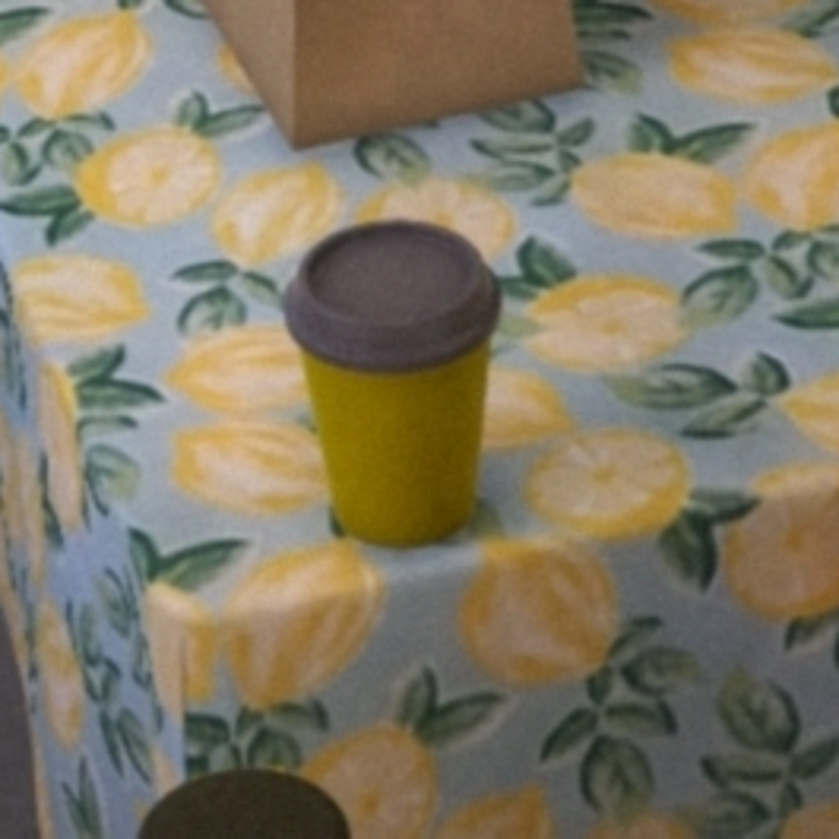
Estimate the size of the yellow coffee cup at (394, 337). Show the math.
Real size ≈ 14.2 cm
Endpoints: (394, 218), (394, 546)
Apparent size = 546 - 218 = 328 px
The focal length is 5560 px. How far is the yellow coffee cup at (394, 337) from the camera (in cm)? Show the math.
Distance = focal length × real size / apparent size = 5560 × 14.2 / 328 = 240.7 cm
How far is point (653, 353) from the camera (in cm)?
253.3
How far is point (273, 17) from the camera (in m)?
2.696
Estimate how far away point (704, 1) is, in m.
2.792
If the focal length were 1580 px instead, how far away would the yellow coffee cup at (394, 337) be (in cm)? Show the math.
Distance = focal length × real size / apparent size = 1580 × 14.2 / 328 = 68.4 cm
